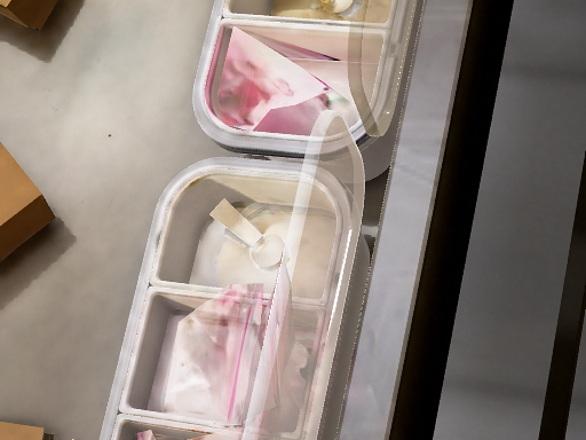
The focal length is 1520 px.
Q: Tell me the distance from the camera to the beige spoon at (228, 214). (Unit: inches)
A: 37.0 inches
Q: Tell me the distance from the camera to the white condiment box at (293, 394). (Unit: inches)
A: 31.2 inches
Q: Tell me the distance from the camera to the spot at (408, 240). (Unit: inches)
A: 33.8 inches
Q: Tell me the distance from the camera to the spot at (47, 91). (Unit: inches)
A: 42.7 inches
Q: Tell me the distance from the camera to the spot at (228, 172). (Unit: inches)
A: 36.6 inches
Q: Tell me the distance from the camera to the spot at (160, 36). (Unit: inches)
A: 42.2 inches
Q: What's the spatial distance between the beige spoon at (228, 214) and the white condiment box at (293, 394) (inches)?
A: 7.1 inches
Q: Please determine how far apart the spot at (228, 172) and the spot at (139, 77) are. (Unit: inches)
A: 6.5 inches
